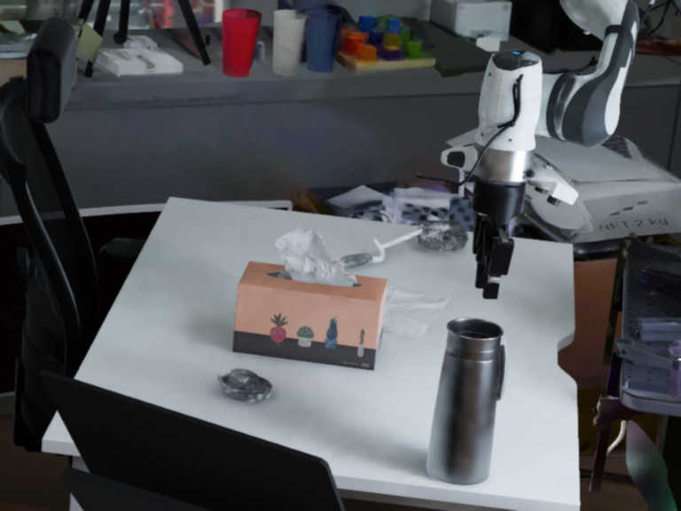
Q: what's the real distance the point at (x=552, y=481) to the steel jug @ (x=487, y=370)
Roughly is fine. Tell me briefly.
A: My estimate is 0.2 m.
Q: The cleaning brush @ (x=440, y=241) and the white tissue @ (x=415, y=308): distance? Roughly is fine. Tell me briefly.
A: It comes to 0.3 m.
Q: Need the closer of the cleaning brush @ (x=440, y=241) and the grey disc @ (x=238, y=379) to the camera. Tell me briefly.
A: The grey disc is in front.
Q: Does the gap between the lens and the pink tissue box @ (x=317, y=317) exceed 6 m? True or false?
A: False.
Q: Depth ordering question: the white tissue @ (x=415, y=308) in front of the steel jug @ (x=487, y=370) relative to the camera? True or false?
A: False.
Q: What's the length of the vector from the point at (x=358, y=403) to the pink tissue box @ (x=317, y=317)? Roughly is fine. Tell me briefly.
A: Close to 0.2 m.
